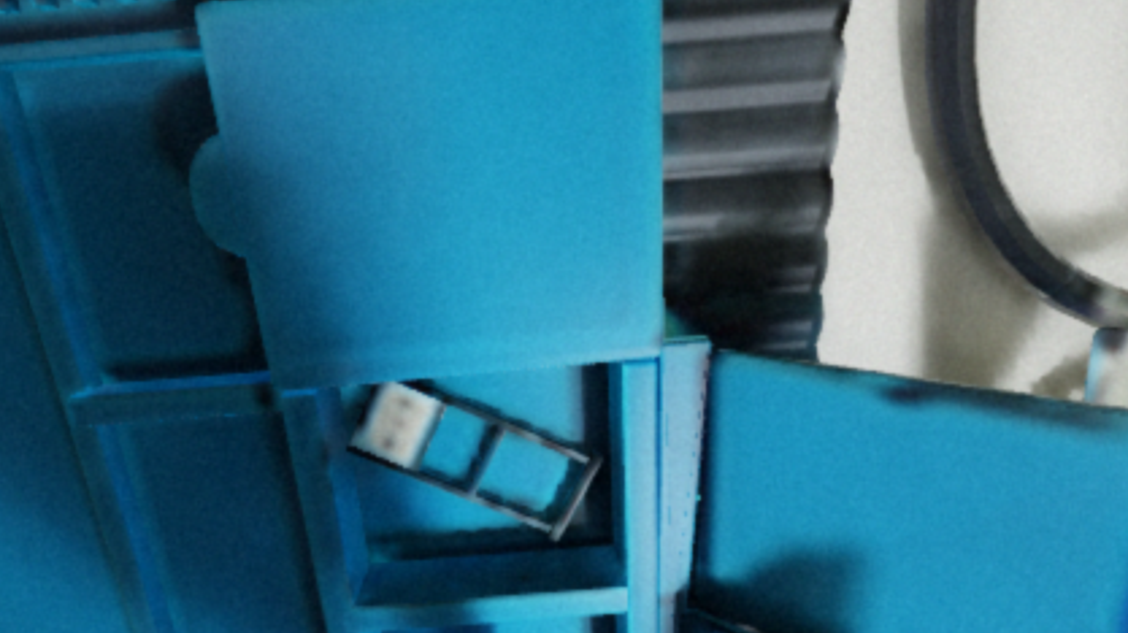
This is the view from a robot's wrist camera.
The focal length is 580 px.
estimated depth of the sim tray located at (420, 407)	9 cm.
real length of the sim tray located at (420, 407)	4 cm.
